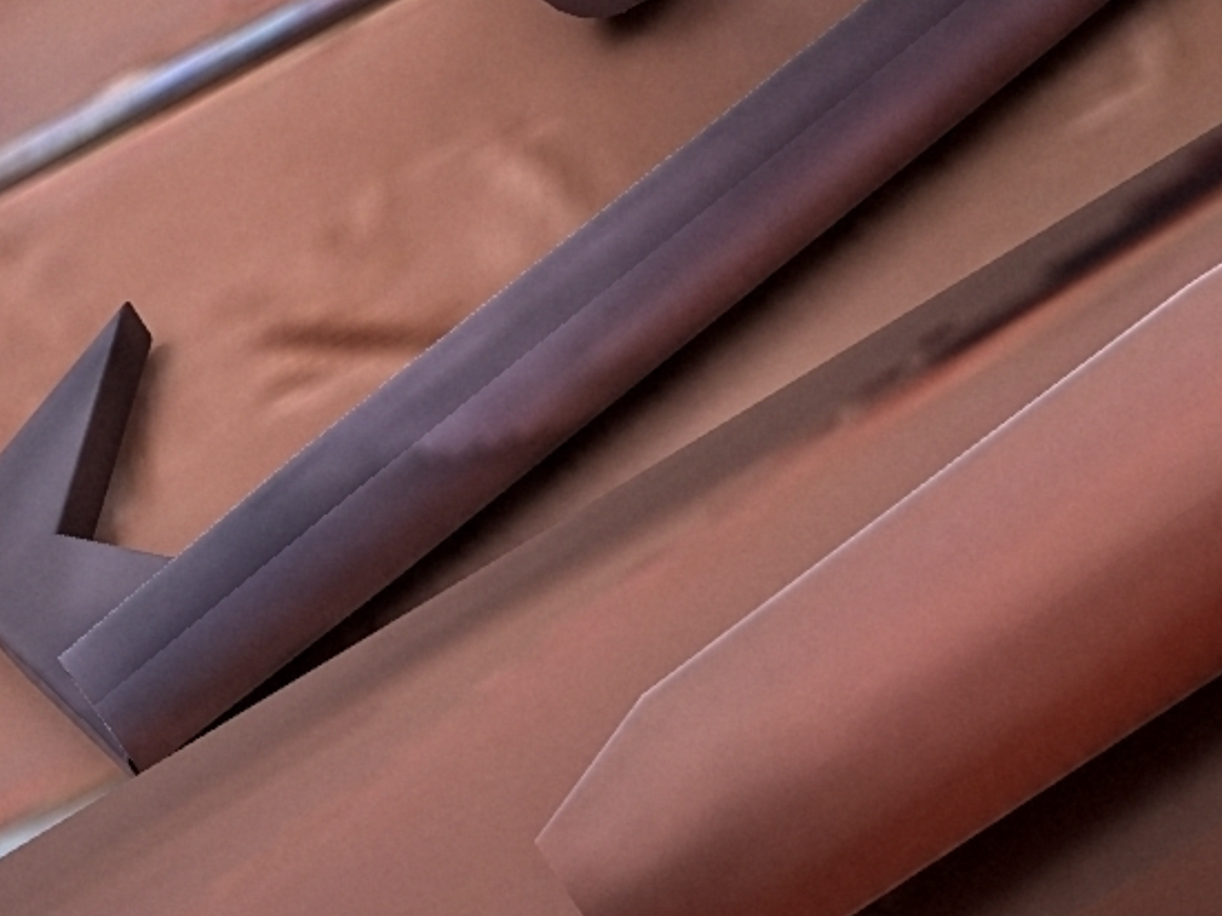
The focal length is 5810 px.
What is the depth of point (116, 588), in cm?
74.0
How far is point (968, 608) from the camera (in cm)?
49.5
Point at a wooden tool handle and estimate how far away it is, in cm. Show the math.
Location: (1003, 611)
Opposite edges: (1016, 412), (1197, 689)
Apparent size = sqrt((1197 - 1016)^2 + (689 - 412)^2) = 331 px
True size ≈ 2.9 cm
Depth = focal length * true size / apparent size = 5810 * 2.9 / 331 = 50.9 cm
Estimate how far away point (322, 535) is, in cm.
71.2
